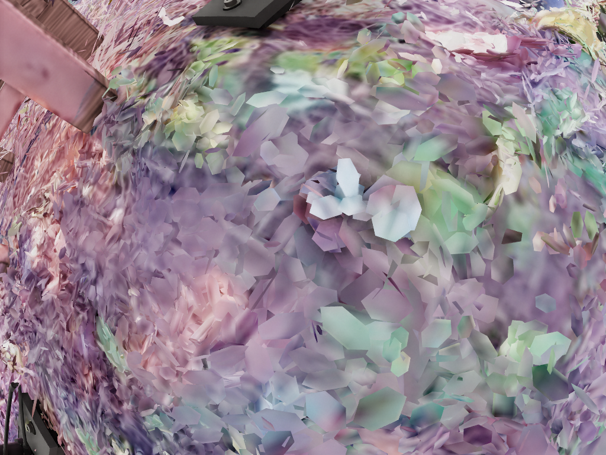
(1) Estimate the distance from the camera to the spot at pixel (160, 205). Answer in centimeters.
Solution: 15 cm.
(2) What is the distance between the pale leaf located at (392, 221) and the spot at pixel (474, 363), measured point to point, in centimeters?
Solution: 7 cm.
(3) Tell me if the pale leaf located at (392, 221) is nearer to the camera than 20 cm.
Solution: Yes.
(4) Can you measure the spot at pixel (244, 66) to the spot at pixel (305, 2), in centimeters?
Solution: 10 cm.
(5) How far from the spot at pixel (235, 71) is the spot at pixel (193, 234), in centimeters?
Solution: 10 cm.
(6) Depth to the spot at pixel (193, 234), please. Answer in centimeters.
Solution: 14 cm.
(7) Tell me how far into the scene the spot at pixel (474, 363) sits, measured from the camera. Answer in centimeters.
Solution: 9 cm.
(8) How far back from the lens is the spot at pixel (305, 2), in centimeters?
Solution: 18 cm.
